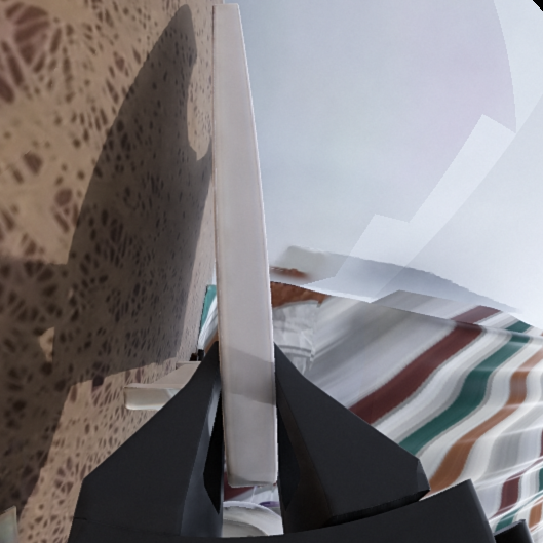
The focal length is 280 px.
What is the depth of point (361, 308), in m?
0.51
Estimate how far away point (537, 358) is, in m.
0.44
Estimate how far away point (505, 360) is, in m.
0.46
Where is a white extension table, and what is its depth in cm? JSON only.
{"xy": [236, 123], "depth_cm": 9.0}
